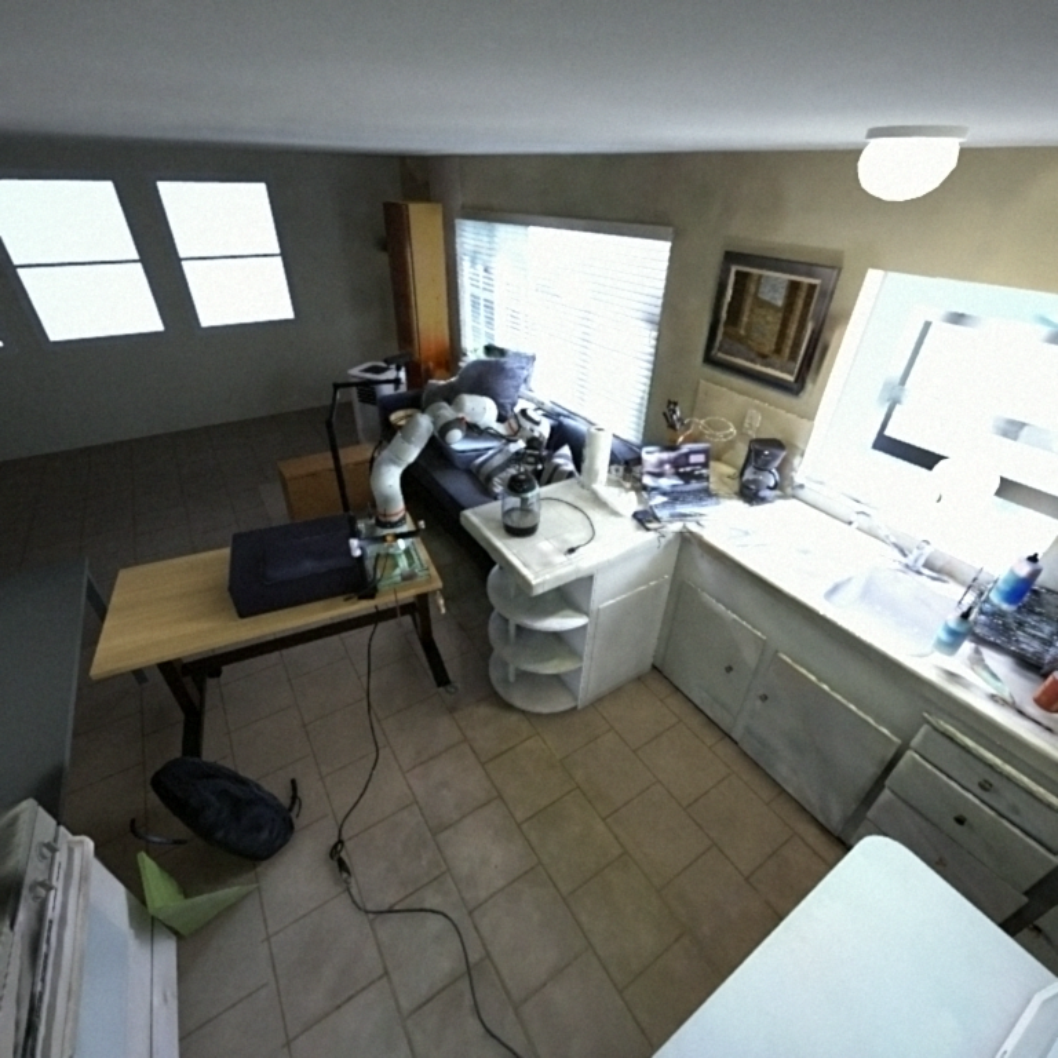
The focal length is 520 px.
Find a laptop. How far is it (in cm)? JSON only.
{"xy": [670, 470], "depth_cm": 240.1}
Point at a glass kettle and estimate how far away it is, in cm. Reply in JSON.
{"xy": [522, 511], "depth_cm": 204.0}
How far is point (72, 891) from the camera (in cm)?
126.8
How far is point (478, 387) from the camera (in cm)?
375.5
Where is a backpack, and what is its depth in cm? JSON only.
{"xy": [196, 801], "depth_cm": 168.2}
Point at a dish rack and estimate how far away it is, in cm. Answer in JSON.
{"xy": [1036, 641], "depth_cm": 167.7}
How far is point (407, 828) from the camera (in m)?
2.068
